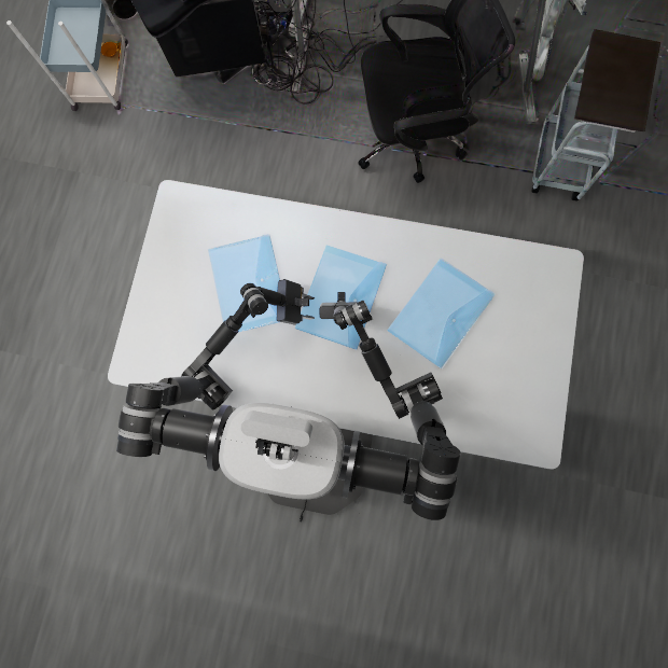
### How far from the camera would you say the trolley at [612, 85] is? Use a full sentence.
The photo places the trolley at [612, 85] at a depth of 2.40 meters.

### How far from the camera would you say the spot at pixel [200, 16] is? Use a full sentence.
The photo places the spot at pixel [200, 16] at a depth of 2.75 meters.

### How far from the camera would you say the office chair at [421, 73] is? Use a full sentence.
The photo places the office chair at [421, 73] at a depth of 2.68 meters.

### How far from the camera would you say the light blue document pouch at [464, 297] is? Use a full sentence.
The photo places the light blue document pouch at [464, 297] at a depth of 2.14 meters.

